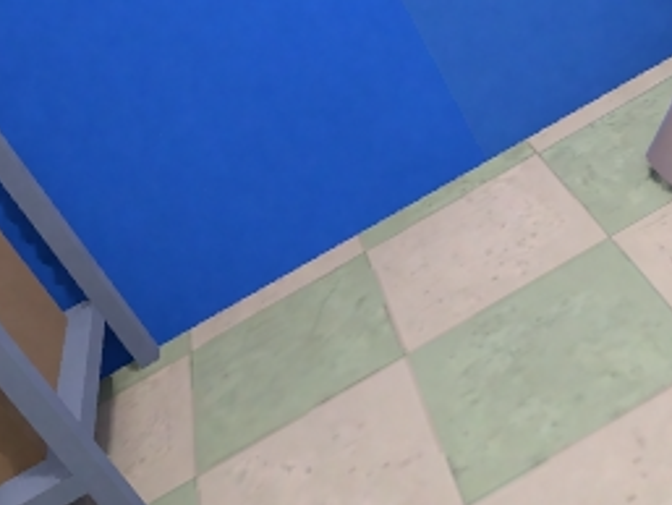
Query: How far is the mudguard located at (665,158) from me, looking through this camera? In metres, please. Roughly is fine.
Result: 1.4
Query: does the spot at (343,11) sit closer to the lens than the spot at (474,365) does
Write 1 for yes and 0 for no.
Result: 0
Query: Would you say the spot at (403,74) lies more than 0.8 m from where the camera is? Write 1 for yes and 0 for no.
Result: 1
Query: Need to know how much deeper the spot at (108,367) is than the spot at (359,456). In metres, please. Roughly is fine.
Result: 0.5
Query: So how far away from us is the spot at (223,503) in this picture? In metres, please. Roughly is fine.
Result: 1.4
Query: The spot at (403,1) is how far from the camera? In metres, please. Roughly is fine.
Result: 1.6
